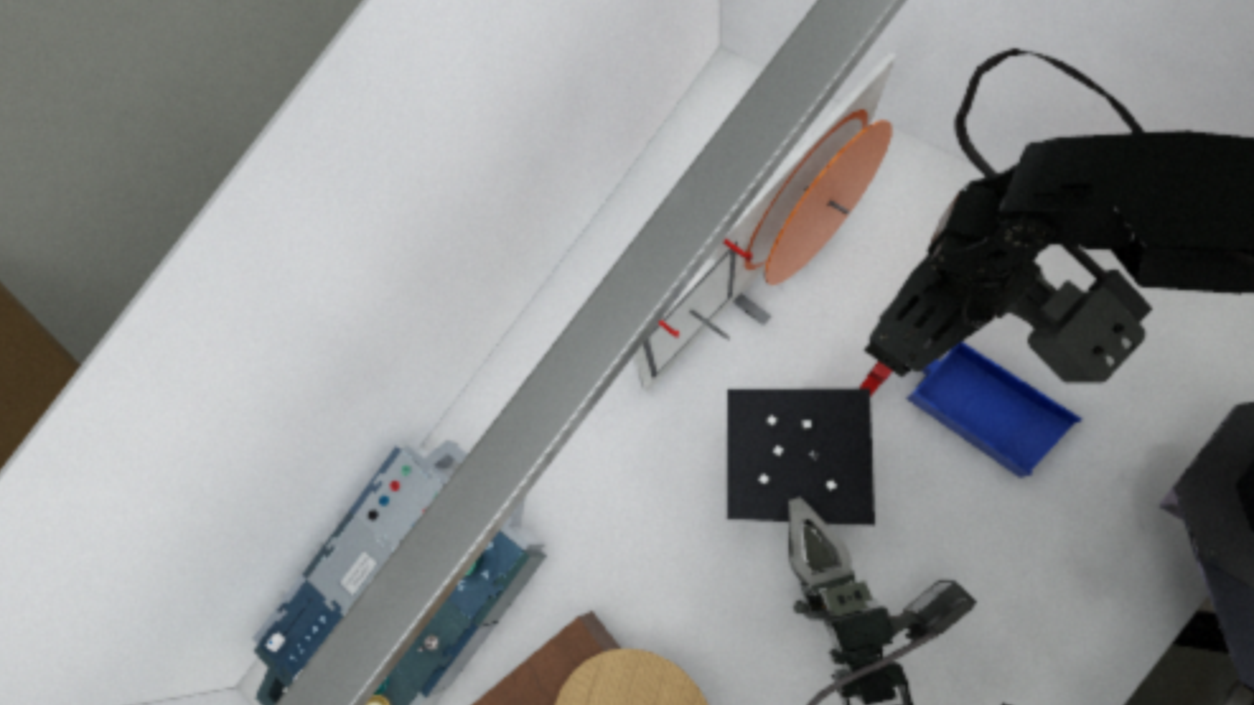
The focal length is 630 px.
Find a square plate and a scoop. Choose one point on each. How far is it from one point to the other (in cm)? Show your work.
Square plate: pixel (769, 500), depth ≈ 65.1 cm
Scoop: pixel (1023, 441), depth ≈ 68.5 cm
Offset across the image ≈ 29.4 cm
Depth offset = 68.5 - 65.1 = 3.4 cm
Straight-line distance = sqrt(offset across the image^2 + depth offset^2) = sqrt(29.4^2 + 3.4^2) = 29.6 cm
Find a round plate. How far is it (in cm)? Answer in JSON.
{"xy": [845, 169], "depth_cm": 63.9}
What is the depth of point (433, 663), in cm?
72.7
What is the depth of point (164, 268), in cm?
44.1
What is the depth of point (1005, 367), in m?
0.71
